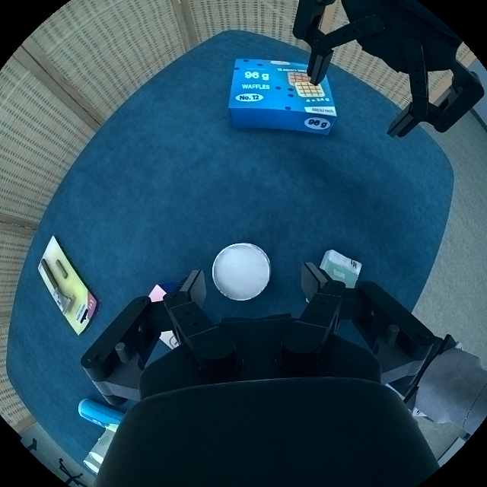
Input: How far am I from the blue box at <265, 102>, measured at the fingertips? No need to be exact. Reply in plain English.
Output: My estimate: 25 cm.
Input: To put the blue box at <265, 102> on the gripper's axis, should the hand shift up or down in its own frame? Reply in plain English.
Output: It's up in the gripper's frame.
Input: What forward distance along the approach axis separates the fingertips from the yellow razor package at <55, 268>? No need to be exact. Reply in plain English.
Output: 11 cm along the approach axis.
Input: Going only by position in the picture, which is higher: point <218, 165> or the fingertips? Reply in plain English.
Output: In the picture, point <218, 165> appears higher than the fingertips.
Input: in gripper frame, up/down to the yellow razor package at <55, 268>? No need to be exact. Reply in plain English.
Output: Go 5 cm down.
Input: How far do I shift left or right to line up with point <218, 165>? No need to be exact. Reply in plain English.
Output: From here, 5 cm to the left.
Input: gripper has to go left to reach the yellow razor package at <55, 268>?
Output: Yes.
